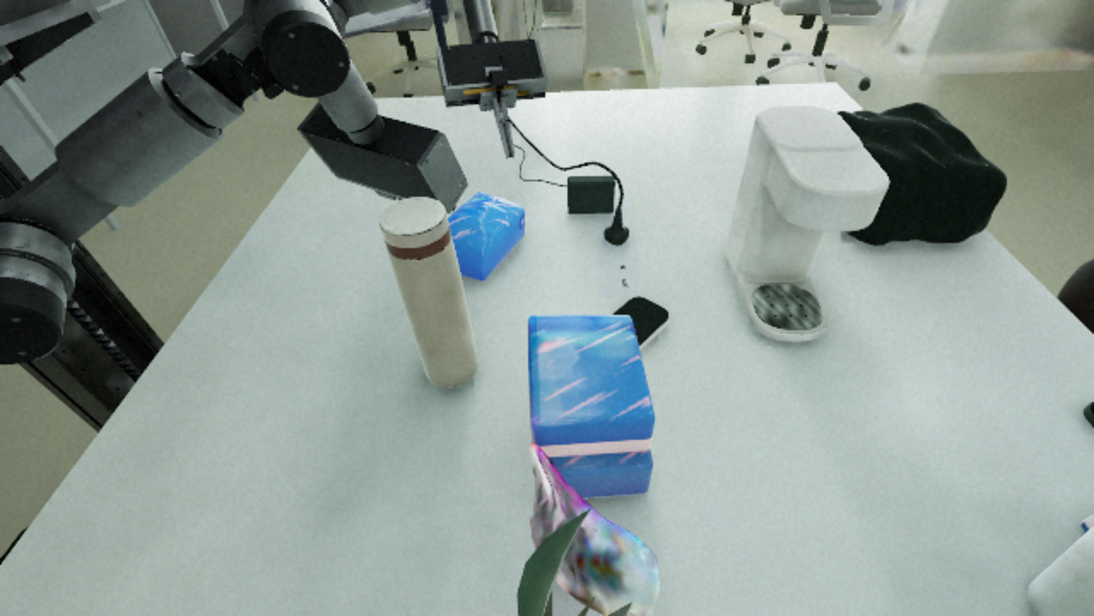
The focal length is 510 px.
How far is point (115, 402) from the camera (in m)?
0.795
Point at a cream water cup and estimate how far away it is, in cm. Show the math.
Pixel: (452, 327)
Opposite edges: (408, 323), (468, 308)
Apparent size = √((468 - 408)² + (323 - 308)²) = 62 px
True size ≈ 6.2 cm
Distance from the camera = focal length × true size / apparent size = 510 × 6.2 / 62 = 51.0 cm
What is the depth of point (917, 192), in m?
0.696
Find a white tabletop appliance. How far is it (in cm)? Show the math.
Pixel: (804, 151)
Opposite edges: (775, 338), (832, 111)
Apparent size = √((832 - 775)² + (338 - 111)²) = 234 px
True size ≈ 27.3 cm
Distance from the camera = focal length × true size / apparent size = 510 × 27.3 / 234 = 59.5 cm
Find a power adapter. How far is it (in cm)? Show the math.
Pixel: (594, 195)
Opposite edges: (567, 194), (614, 194)
Apparent size = 614 - 567 = 47 px
True size ≈ 7.5 cm
Distance from the camera = focal length × true size / apparent size = 510 × 7.5 / 47 = 81.4 cm
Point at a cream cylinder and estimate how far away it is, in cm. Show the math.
Pixel: (426, 219)
Opposite edges: (383, 236), (447, 220)
Apparent size = √((447 - 383)² + (236 - 220)²) = 66 px
True size ≈ 5.8 cm
Distance from the camera = focal length × true size / apparent size = 510 × 5.8 / 66 = 44.8 cm
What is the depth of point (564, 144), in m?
1.029
